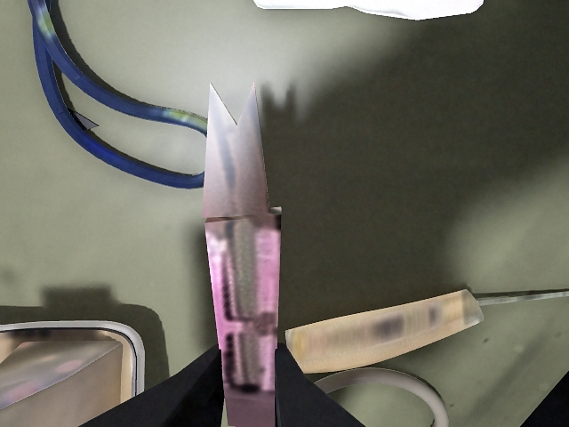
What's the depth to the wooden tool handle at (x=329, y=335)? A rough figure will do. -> Roughly 18 cm.
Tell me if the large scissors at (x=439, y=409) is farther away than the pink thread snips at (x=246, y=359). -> Yes.
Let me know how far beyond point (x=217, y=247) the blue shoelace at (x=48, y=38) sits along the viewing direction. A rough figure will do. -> Roughly 4 cm.
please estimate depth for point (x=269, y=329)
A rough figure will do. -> Roughly 12 cm.
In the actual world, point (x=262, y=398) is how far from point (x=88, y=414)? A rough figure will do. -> Roughly 8 cm.
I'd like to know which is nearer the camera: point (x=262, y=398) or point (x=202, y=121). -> Point (x=262, y=398).
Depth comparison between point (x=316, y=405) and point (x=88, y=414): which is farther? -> Point (x=88, y=414).
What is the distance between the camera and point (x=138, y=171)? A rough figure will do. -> Roughly 17 cm.
